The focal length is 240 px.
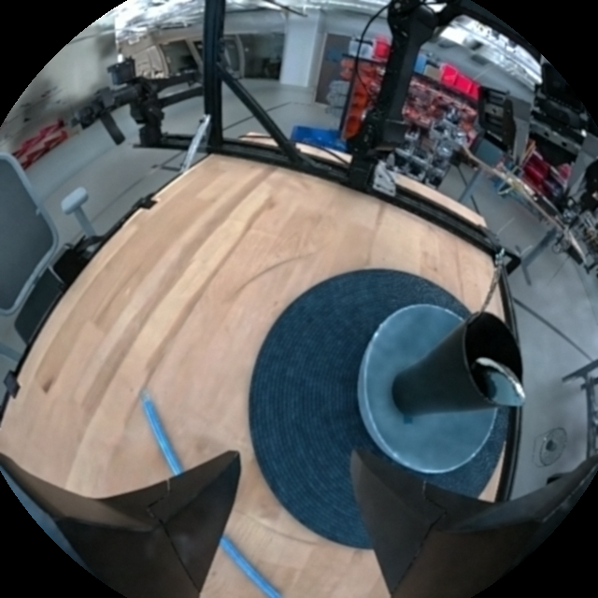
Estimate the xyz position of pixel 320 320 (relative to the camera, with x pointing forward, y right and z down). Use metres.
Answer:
(0.280, 0.025, 0.025)

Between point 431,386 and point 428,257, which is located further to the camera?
point 428,257

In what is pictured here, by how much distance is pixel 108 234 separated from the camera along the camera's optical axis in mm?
314

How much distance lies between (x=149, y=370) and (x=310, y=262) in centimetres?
25.2

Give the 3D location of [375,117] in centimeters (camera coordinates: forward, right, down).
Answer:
(32.3, 13.6, -32.5)

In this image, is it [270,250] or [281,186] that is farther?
[281,186]

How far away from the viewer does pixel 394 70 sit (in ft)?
0.79

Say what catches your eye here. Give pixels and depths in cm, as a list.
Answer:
- fork (492,290): 11.7 cm
- spoon (493,387): 10.8 cm
- blue straw (167,452): 17.6 cm

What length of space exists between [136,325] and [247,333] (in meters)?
0.14

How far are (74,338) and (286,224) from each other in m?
0.37

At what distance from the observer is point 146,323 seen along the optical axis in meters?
0.25

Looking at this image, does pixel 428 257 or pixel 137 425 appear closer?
pixel 137 425

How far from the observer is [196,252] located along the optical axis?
0.32m

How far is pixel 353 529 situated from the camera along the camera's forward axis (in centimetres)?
15.6

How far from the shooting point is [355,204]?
42.5 cm

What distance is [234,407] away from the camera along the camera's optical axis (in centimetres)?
21.9

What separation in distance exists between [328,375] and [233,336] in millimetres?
114

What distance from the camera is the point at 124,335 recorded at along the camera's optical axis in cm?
23.7
